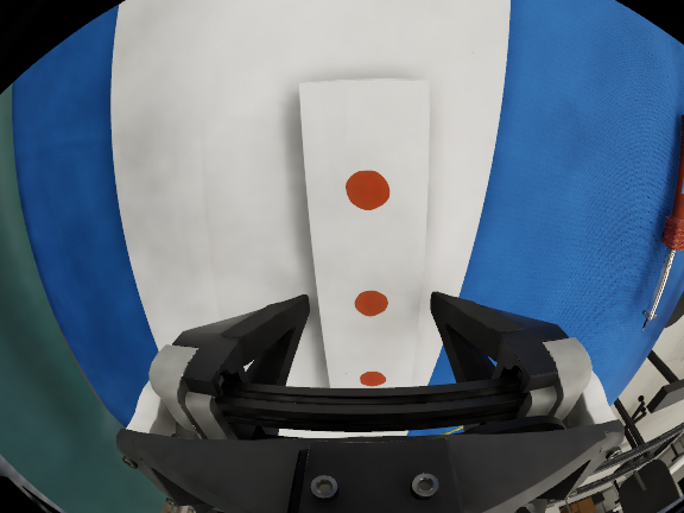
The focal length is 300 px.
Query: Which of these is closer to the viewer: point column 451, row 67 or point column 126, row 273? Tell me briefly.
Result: Point column 451, row 67 is the nearer one.
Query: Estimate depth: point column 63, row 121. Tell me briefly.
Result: It's 5.8 in away.
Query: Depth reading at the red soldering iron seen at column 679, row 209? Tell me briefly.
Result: It's about 5.0 in away.
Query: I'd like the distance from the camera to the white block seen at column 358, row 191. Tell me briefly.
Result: Around 5.1 in.
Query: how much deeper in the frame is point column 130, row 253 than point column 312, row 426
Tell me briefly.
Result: Around 3.7 in deeper.
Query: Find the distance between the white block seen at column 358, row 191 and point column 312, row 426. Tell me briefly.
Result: My estimate is 3.8 in.
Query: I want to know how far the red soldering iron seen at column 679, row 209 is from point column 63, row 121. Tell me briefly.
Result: Roughly 19.4 in.
